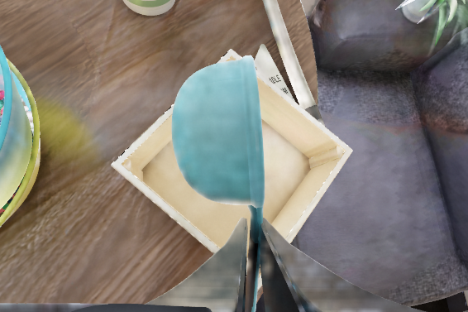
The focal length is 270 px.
so is the yellow green bowl at (35, 157) left of the tool tip or what
True or false?
Answer:
True
how far till the fingertips are even with the yellow green bowl at (35, 157)
Answer:
57 millimetres in the pointing direction.
